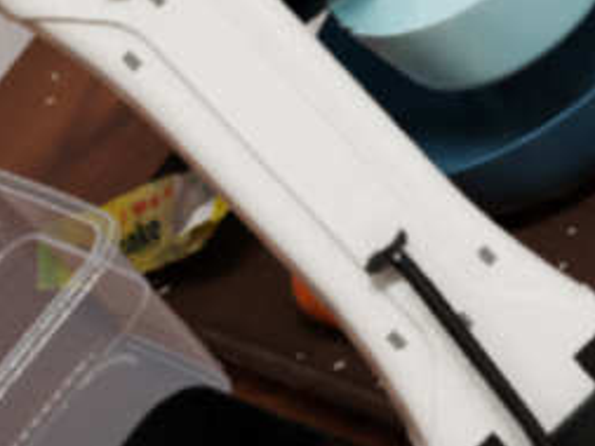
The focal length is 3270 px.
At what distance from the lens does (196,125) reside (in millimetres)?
858

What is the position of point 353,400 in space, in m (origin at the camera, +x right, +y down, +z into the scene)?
(0.021, 0.067, 1.241)

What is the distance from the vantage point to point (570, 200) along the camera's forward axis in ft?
4.16

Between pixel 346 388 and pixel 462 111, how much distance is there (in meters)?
0.15

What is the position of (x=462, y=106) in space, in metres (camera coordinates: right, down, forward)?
(0.068, -0.048, 1.351)

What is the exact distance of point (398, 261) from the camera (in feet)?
2.83

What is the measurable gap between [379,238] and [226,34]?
0.07 meters

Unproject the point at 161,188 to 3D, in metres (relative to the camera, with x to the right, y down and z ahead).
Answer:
(-0.059, -0.015, 1.415)

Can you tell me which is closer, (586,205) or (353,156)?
(353,156)

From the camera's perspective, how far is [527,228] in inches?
50.10

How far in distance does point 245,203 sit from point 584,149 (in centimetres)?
38.9

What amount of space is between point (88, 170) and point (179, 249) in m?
0.17

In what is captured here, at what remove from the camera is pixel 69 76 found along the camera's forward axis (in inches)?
62.91

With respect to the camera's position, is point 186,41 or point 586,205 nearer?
point 186,41

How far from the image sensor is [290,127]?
85.8 cm

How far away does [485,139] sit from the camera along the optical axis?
1325mm

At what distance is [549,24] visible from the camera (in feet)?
4.09

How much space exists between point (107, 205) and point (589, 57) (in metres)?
0.24

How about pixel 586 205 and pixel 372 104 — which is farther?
pixel 586 205

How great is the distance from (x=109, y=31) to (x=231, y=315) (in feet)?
1.69

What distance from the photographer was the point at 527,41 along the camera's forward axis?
124.8cm
